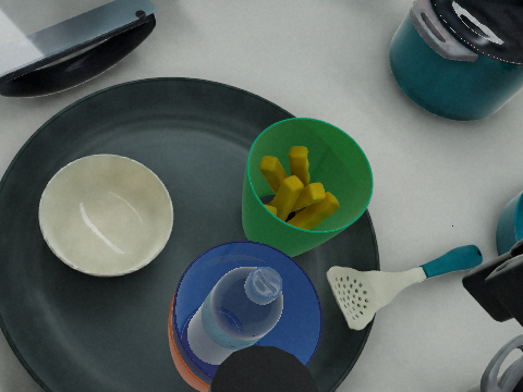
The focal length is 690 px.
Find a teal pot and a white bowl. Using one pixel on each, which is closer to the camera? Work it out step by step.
Teal pot: pixel (438, 63), depth ≈ 50.8 cm
White bowl: pixel (123, 204), depth ≈ 45.8 cm
Compare the depths: 45.8 < 50.8
Closer: white bowl
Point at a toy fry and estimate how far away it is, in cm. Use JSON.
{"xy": [272, 173], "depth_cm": 43.8}
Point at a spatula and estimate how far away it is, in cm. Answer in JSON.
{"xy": [378, 289], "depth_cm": 43.3}
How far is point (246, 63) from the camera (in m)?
0.55
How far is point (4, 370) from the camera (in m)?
0.41
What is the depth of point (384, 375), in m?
0.45
